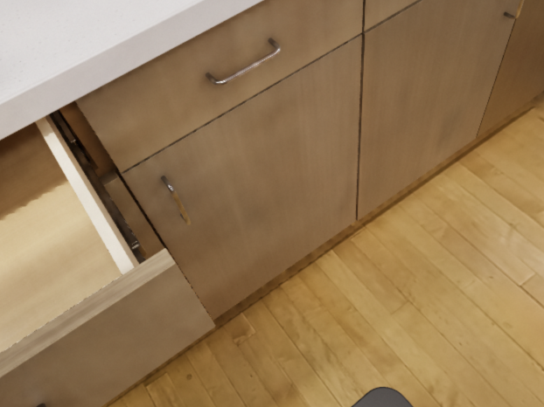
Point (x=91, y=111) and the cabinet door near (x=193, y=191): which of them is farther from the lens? The cabinet door near (x=193, y=191)
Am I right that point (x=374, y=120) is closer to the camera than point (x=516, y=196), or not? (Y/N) Y
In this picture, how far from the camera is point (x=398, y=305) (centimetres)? 119.0cm
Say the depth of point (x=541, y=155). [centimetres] 138.4cm
